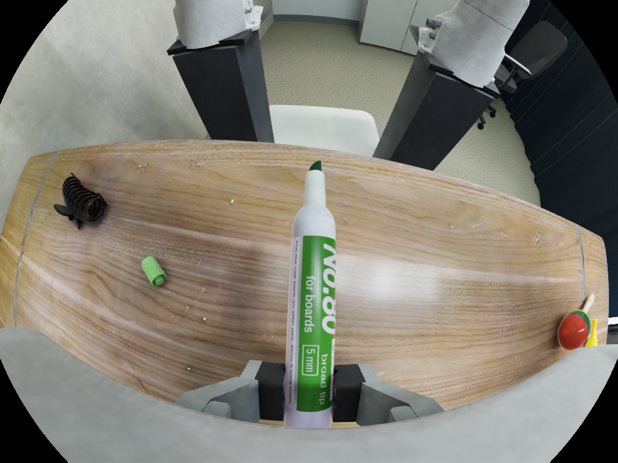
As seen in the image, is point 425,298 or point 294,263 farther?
point 425,298

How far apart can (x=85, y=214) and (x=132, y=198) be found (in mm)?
66

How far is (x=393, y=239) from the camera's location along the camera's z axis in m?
0.205

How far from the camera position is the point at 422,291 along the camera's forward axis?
0.191 meters

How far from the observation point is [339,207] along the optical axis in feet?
0.698

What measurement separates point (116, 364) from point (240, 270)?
188mm

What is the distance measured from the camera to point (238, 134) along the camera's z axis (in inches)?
21.83

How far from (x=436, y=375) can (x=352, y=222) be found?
17.4 centimetres

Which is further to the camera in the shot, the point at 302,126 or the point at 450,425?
the point at 302,126

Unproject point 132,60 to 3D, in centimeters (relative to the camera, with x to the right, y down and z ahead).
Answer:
(-67.4, -65.3, 51.6)

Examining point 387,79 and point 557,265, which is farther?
point 387,79

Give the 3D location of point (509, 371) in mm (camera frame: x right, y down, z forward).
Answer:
(237, 165, 162)

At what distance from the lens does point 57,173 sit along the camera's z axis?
22.4 cm

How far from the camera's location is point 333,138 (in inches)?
33.02

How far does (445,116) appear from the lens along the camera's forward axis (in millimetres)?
384

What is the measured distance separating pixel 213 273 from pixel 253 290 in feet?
0.133

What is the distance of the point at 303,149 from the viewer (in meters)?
0.231
